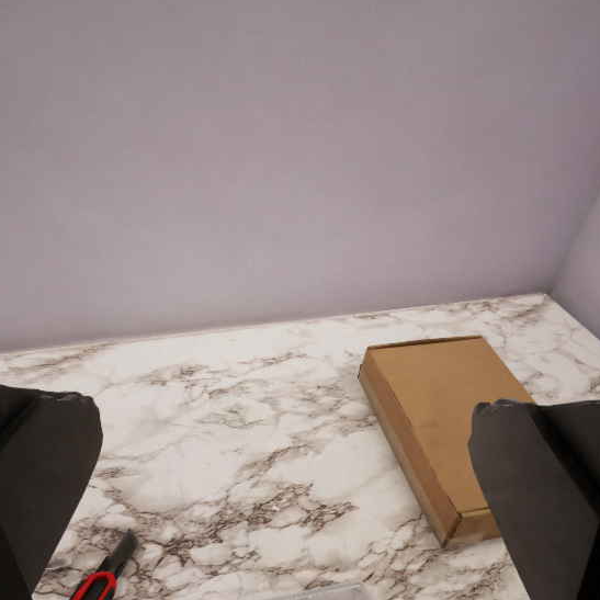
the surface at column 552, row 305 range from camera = 996 millimetres
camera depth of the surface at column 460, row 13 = 662 millimetres
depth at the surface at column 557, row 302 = 1054 millimetres
